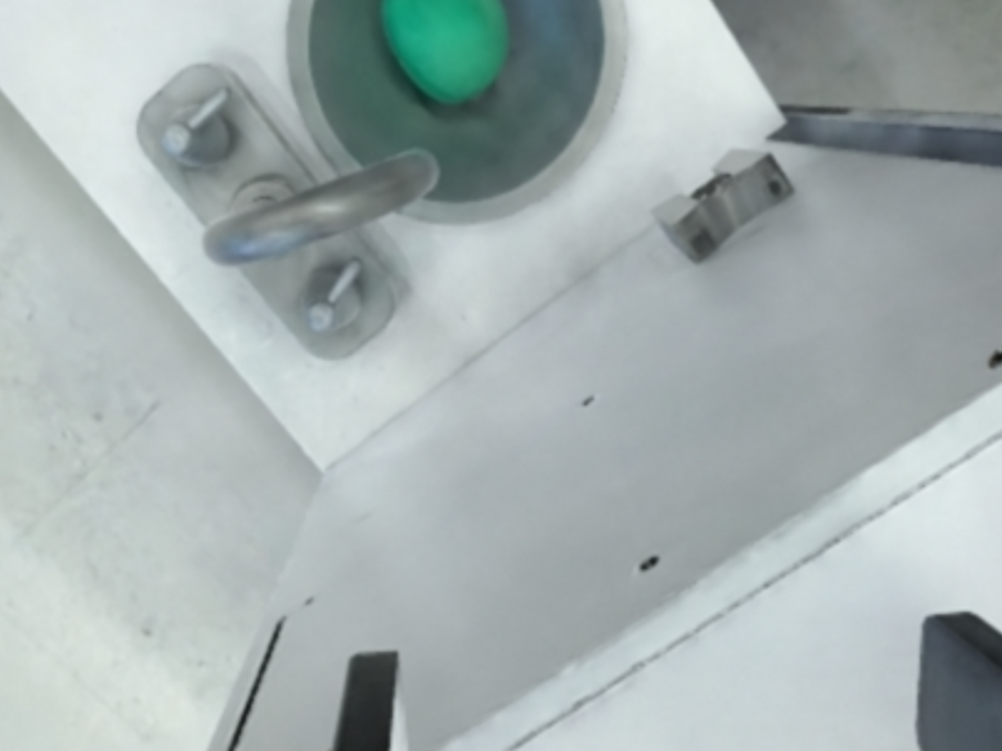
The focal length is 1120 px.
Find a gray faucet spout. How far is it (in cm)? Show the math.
Position in the image: (234, 247)
Edges: (204, 248), (439, 170)
Size in pixels = √((439 − 204)² + (248 − 170)²) = 248 px
Real size ≈ 10.1 cm
Depth = focal length × real size ÷ size in pixels = 1120 × 10.1 ÷ 248 = 45.6 cm
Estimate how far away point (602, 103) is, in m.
0.550
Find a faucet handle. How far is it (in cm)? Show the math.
Position in the image: (187, 140)
Edges: (189, 106), (221, 161)
Size in pixels = √((221 − 189)² + (161 − 106)²) = 64 px
Real size ≈ 3.0 cm
Depth = focal length × real size ÷ size in pixels = 1120 × 3.0 ÷ 64 = 52.5 cm
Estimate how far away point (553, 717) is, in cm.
24.2
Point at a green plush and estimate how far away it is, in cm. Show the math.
Position in the image: (466, 58)
Edges: (392, 54), (499, 0)
Size in pixels = √((499 − 392)² + (54 − 0)²) = 120 px
Real size ≈ 5.9 cm
Depth = focal length × real size ÷ size in pixels = 1120 × 5.9 ÷ 120 = 55.1 cm
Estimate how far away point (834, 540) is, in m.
0.226
